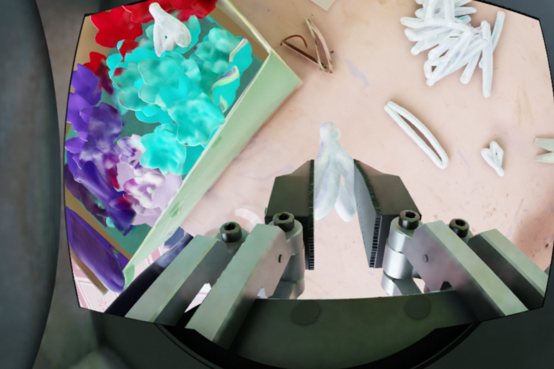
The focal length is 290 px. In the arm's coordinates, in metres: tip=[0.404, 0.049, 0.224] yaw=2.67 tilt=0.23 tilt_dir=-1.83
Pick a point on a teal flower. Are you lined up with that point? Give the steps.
Teal flower: pixel (214, 51)
Where the gripper would land: (331, 139)
Offset right in the image ≈ -0.073 m
Offset up in the image ≈ 0.067 m
Image right, in the arm's axes = (cos(yaw), sin(yaw)) = (cos(2.67), sin(2.67)) = (-0.891, 0.454)
Image up, in the arm's axes = (-sin(yaw), cos(yaw)) = (-0.454, -0.891)
Move = offset right × image right + offset up × image up = -0.073 × (-0.891, 0.454) + 0.067 × (-0.454, -0.891) = (0.035, -0.093) m
New position = tip + move = (0.404, 0.049) + (0.035, -0.093) = (0.439, -0.044) m
Length of the move = √(0.035² + (-0.093)²) = 0.099 m
Lined up (within 0.02 m)? 0.099 ≥ 0.02, so no
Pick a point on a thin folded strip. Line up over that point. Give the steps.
Thin folded strip: pixel (296, 49)
Where the gripper would land: (331, 139)
Offset right in the image ≈ -0.034 m
Offset up in the image ≈ 0.094 m
Image right, in the arm's axes = (cos(yaw), sin(yaw)) = (cos(2.67), sin(2.67)) = (-0.891, 0.454)
Image up, in the arm's axes = (-sin(yaw), cos(yaw)) = (-0.454, -0.891)
Move = offset right × image right + offset up × image up = -0.034 × (-0.891, 0.454) + 0.094 × (-0.454, -0.891) = (-0.012, -0.099) m
New position = tip + move = (0.404, 0.049) + (-0.012, -0.099) = (0.392, -0.050) m
Length of the move = √((-0.012)² + (-0.099)²) = 0.100 m
Lined up to begin with (within 0.02 m)? 0.100 ≥ 0.02, so no
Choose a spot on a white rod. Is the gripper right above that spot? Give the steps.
White rod: pixel (447, 10)
Where the gripper would land: (331, 139)
Offset right in the image ≈ 0.120 m
Offset up in the image ≈ 0.140 m
Image right, in the arm's axes = (cos(yaw), sin(yaw)) = (cos(2.67), sin(2.67)) = (-0.891, 0.454)
Image up, in the arm's axes = (-sin(yaw), cos(yaw)) = (-0.454, -0.891)
Move = offset right × image right + offset up × image up = 0.120 × (-0.891, 0.454) + 0.140 × (-0.454, -0.891) = (-0.170, -0.070) m
New position = tip + move = (0.404, 0.049) + (-0.170, -0.070) = (0.234, -0.021) m
Length of the move = √((-0.170)² + (-0.070)²) = 0.184 m
Lined up (within 0.02 m)? 0.184 ≥ 0.02, so no
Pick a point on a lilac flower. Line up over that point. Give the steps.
Lilac flower: pixel (135, 187)
Where the gripper would land: (331, 139)
Offset right in the image ≈ -0.145 m
Offset up in the image ≈ -0.021 m
Image right, in the arm's axes = (cos(yaw), sin(yaw)) = (cos(2.67), sin(2.67)) = (-0.891, 0.454)
Image up, in the arm's axes = (-sin(yaw), cos(yaw)) = (-0.454, -0.891)
Move = offset right × image right + offset up × image up = -0.145 × (-0.891, 0.454) + (-0.021) × (-0.454, -0.891) = (0.139, -0.047) m
New position = tip + move = (0.404, 0.049) + (0.139, -0.047) = (0.543, 0.002) m
Length of the move = √(0.139² + (-0.047)²) = 0.147 m
Lined up to begin with (within 0.02 m)? 0.147 ≥ 0.02, so no
